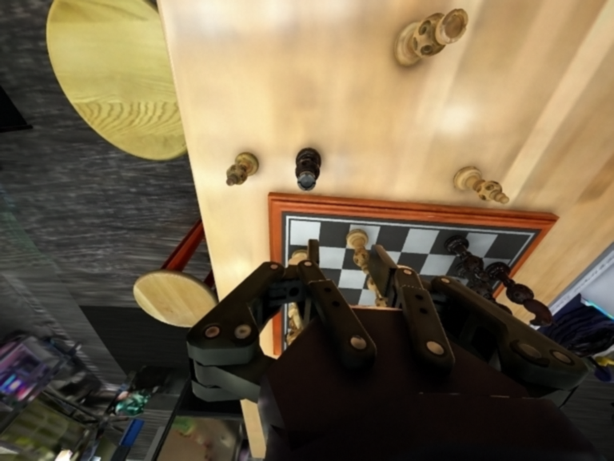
Q: Tell me how far it is between the light chess pawn located at column 486, row 192 and the dark pawn located at column 472, row 266. [cm] A rough figure will do.
A: about 9 centimeters
Q: Which is closer to where the photo was taken from, the dark pawn located at column 472, row 266 or the spot at pixel column 257, row 27?
A: the spot at pixel column 257, row 27
Q: Range to the spot at pixel column 45, row 169 in cm? A rough figure will do.
A: about 130 centimeters
Q: Range to the spot at pixel column 329, row 45 in cm? A rough figure will do.
A: about 21 centimeters
Q: Estimate the true distance between the spot at pixel column 329, row 45 and the spot at pixel column 257, row 27. [cm] A rough figure will do.
A: about 7 centimeters
Q: Work out how far the spot at pixel column 428, row 90 is from the spot at pixel column 285, row 201. [cm] A rough figure will do.
A: about 19 centimeters
